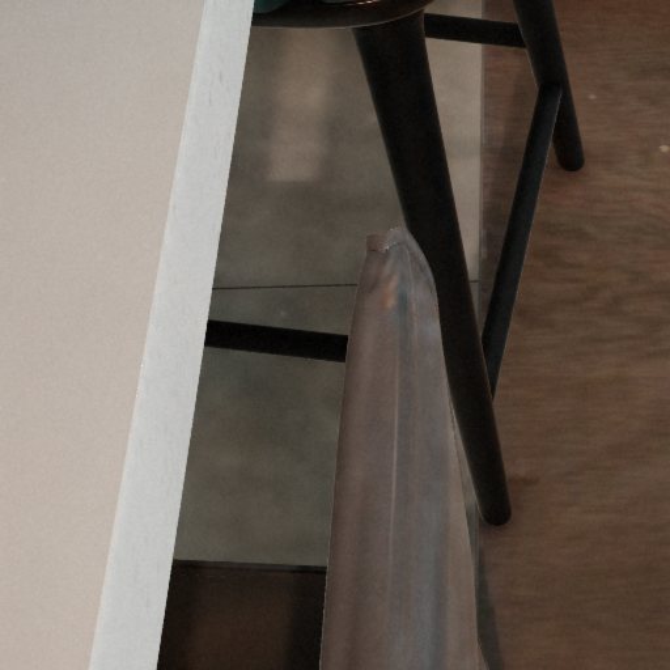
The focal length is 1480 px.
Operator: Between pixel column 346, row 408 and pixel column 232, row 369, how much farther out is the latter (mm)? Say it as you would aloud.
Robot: Nine hundred eighty-four millimetres
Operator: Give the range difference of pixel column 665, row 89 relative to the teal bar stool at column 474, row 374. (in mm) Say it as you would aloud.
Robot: Three hundred ninety-seven millimetres
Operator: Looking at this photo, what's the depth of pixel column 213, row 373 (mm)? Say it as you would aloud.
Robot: One thousand three hundred forty-five millimetres
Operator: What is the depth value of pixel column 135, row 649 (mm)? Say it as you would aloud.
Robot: Two hundred eighty-four millimetres
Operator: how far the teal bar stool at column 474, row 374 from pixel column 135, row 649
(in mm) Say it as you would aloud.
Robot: Eight hundred thirteen millimetres
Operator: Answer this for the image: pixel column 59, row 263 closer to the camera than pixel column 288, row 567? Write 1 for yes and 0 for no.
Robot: 1
